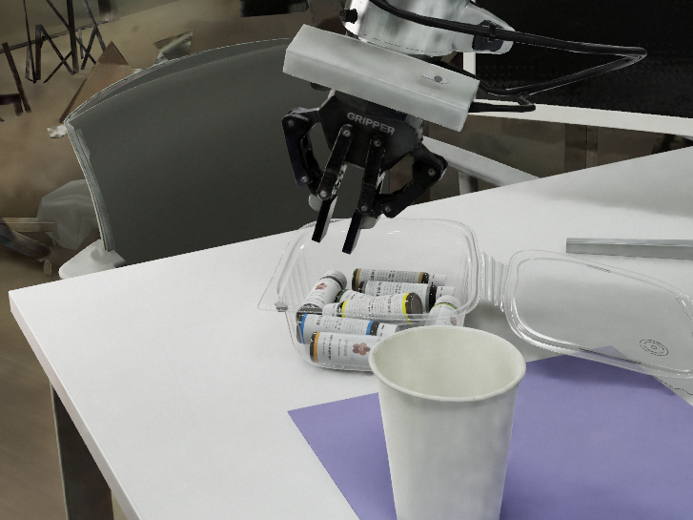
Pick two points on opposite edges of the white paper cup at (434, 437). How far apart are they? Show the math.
Actual span ≈ 7.3 cm
Edges: (387, 446), (512, 423)
Span in the image = √((512 − 387)² + (446 − 423)²) = 127 px
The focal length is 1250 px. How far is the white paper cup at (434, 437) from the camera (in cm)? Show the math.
Distance from the camera = focal length × actual span ÷ span in the image = 1250 × 7.3 ÷ 127 = 71.9 cm
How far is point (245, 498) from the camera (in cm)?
80.2
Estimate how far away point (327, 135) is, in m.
0.990
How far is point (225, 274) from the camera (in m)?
1.142
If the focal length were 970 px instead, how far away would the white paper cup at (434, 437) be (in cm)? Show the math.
Distance from the camera = focal length × actual span ÷ span in the image = 970 × 7.3 ÷ 127 = 55.8 cm
